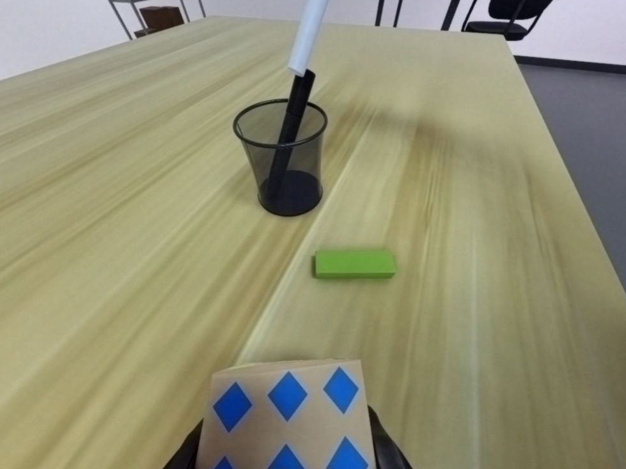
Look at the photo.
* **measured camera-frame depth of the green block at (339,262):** 18.8 centimetres.
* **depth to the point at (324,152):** 31.2 centimetres.
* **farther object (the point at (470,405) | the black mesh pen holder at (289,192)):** The black mesh pen holder at (289,192).
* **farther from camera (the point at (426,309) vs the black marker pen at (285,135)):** The black marker pen at (285,135).
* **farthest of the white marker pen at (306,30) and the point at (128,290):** The point at (128,290).
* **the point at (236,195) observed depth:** 26.1 centimetres.
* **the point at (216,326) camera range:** 17.1 centimetres.
